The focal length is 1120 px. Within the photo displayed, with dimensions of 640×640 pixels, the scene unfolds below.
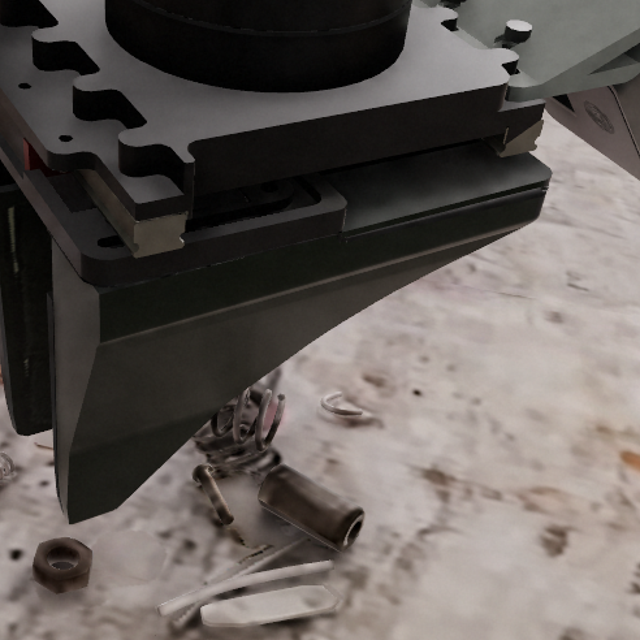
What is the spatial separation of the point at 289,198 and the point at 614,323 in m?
0.257

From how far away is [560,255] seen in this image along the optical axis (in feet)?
1.546

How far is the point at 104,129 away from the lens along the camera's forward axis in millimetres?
193

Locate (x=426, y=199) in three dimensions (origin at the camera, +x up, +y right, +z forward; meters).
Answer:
(0.023, 0.020, 0.219)

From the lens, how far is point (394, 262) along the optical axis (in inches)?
8.71

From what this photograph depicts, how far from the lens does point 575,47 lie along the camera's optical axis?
0.224 metres

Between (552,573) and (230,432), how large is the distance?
0.333 feet

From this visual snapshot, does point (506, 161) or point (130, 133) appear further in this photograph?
point (506, 161)

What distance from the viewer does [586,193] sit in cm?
52.7

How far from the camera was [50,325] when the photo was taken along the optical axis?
8.39 inches

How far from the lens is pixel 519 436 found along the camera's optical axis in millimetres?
361

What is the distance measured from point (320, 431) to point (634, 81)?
148 mm

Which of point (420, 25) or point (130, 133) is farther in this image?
point (420, 25)

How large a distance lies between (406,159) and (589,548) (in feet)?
0.479

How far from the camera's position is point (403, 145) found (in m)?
0.207

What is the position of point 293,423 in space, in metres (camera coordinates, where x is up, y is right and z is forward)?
(-0.032, -0.008, 0.346)
